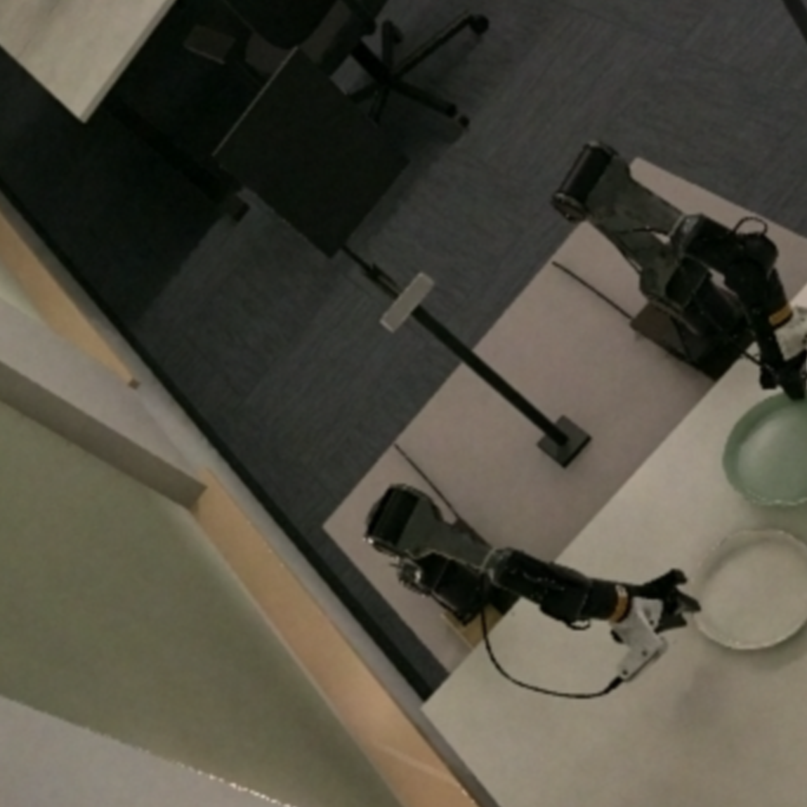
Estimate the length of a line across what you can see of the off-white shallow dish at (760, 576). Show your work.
True size ≈ 17.8 cm
Edges: (753, 529), (753, 648)
Apparent size = 648 − 529 = 119 px
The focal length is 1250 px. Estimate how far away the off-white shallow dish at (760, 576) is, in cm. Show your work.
Distance = focal length × true size ÷ apparent size = 1250 × 17.8 ÷ 119 = 187.0 cm
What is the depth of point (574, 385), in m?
2.223
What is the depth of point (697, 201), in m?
2.195
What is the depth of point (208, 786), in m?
1.663
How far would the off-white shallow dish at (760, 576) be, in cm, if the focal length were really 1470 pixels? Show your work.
Distance = focal length × true size ÷ apparent size = 1470 × 17.8 ÷ 119 = 219.9 cm
